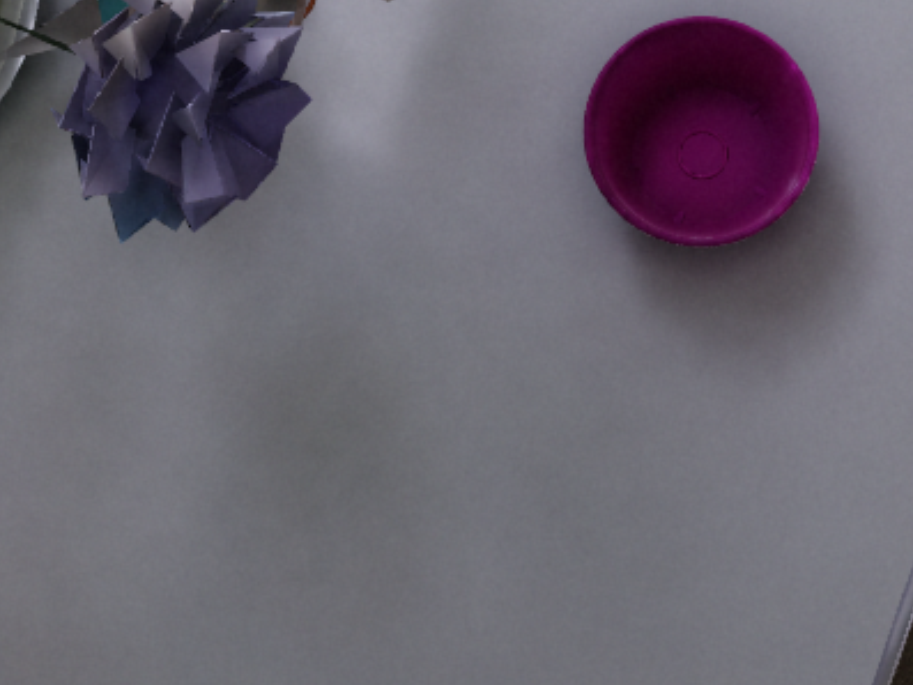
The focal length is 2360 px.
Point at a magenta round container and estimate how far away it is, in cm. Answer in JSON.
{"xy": [743, 145], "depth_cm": 62.6}
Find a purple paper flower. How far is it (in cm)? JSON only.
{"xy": [162, 143], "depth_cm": 51.8}
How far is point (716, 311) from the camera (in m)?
0.622
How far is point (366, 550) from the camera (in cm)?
61.0
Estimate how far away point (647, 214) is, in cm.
61.6
